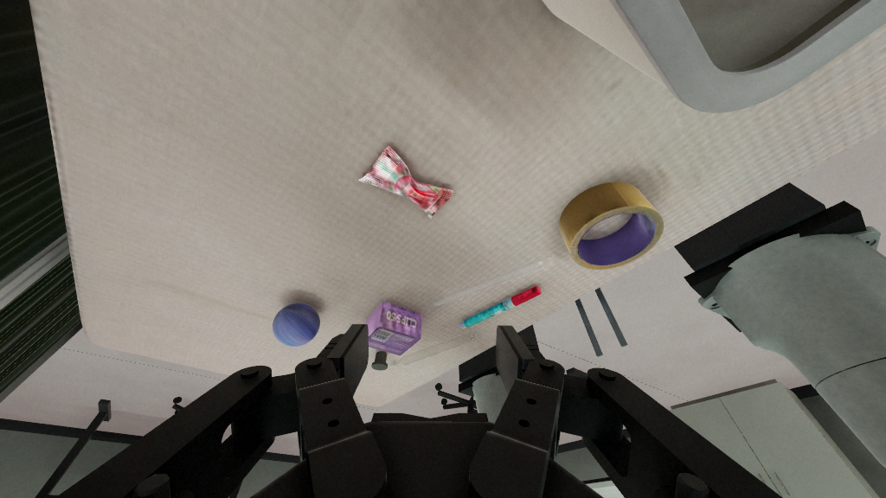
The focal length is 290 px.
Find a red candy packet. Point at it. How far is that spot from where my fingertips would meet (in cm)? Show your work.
Where the fingertips would meet: pixel (432, 344), depth ~ 14.7 cm
Red candy packet: pixel (394, 173), depth ~ 29.4 cm
Forward = object depth - fingertip depth = 29.4 - 14.7 = 14.7 cm
Right of the fingertips ~ -4.3 cm
Down from the fingertips ~ -12.3 cm
Distance = sqrt(forward**2 + right**2 + down**2) = sqrt(14.7**2 + (-4.3)**2 + (-12.3)**2) = 19.6 cm
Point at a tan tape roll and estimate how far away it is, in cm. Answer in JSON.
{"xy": [631, 198], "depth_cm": 28.9}
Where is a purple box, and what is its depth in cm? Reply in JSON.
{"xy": [382, 327], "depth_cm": 42.7}
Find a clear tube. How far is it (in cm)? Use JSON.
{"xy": [432, 350], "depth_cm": 54.7}
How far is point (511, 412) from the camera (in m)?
0.07
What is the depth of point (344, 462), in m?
0.05
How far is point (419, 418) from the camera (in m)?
0.08
